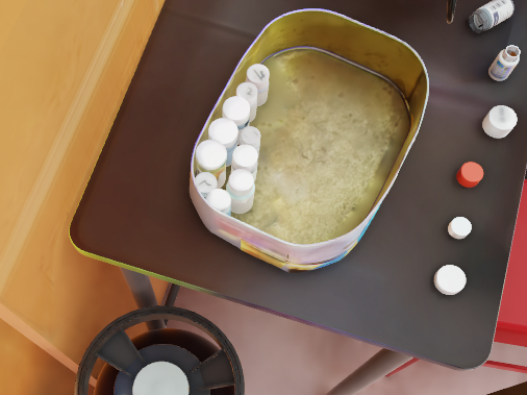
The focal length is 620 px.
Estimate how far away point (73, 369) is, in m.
1.05
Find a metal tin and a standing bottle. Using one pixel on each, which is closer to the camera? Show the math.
Metal tin: at (373, 107), depth ≈ 77.3 cm
Standing bottle: at (214, 150), depth ≈ 68.5 cm
Depths: 68.5 < 77.3
Closer: standing bottle
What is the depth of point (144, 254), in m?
0.72
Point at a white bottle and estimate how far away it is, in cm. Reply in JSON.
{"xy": [498, 9], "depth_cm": 78.9}
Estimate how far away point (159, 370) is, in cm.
84.8
